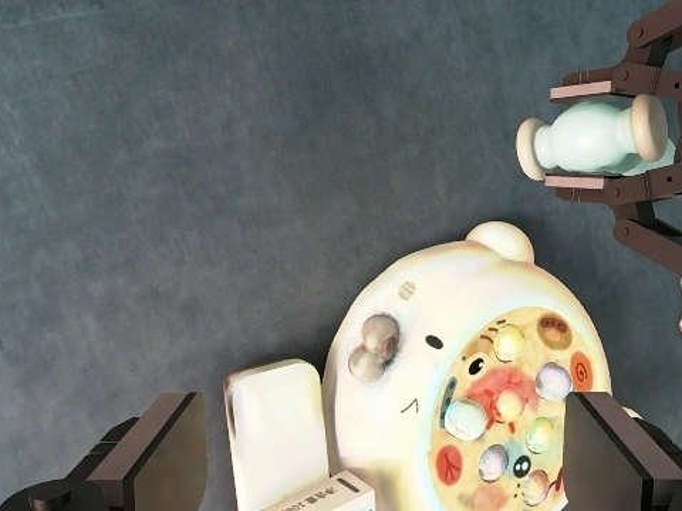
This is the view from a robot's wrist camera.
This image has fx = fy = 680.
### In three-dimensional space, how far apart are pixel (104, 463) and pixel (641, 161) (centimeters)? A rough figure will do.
35 centimeters.

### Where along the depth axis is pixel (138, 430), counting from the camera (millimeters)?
112 millimeters.

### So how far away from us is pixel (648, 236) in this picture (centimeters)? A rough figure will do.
30 centimeters.

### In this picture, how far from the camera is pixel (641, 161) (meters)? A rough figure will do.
0.37 meters.

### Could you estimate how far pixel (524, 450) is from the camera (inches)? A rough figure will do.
17 inches.

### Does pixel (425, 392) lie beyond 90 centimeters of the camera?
No.

